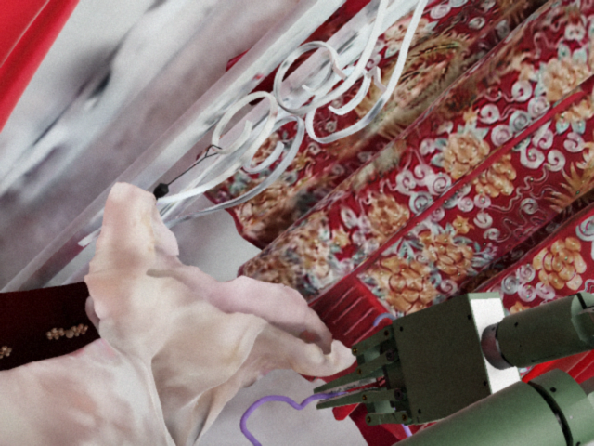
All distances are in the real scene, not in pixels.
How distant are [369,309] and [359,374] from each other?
295mm

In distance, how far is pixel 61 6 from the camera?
2.427ft

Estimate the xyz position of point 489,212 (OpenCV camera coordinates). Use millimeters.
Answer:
(218, -12, 1110)

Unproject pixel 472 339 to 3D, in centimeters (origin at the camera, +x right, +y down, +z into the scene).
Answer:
(14.1, 9.3, 78.8)

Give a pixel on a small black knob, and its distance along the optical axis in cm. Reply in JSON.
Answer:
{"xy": [164, 190], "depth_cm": 107.3}

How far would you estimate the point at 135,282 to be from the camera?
100.4cm

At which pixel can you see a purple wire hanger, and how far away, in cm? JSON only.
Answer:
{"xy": [255, 443], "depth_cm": 86.2}

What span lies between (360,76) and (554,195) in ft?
0.932

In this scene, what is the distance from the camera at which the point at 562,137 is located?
3.507 feet

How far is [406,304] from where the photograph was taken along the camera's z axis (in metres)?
1.179

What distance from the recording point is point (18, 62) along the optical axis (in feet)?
2.498

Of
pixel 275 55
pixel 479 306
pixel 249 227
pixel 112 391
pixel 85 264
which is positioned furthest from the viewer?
pixel 249 227

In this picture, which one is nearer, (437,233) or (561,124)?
(561,124)

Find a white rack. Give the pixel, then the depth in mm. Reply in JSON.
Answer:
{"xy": [148, 167], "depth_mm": 1114}

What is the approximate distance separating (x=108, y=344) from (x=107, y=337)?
0.044m

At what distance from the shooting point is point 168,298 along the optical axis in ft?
3.380

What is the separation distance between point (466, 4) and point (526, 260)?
32.3cm

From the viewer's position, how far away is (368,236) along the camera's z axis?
1180mm

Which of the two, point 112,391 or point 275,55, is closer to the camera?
point 112,391

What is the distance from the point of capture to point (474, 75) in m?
1.153
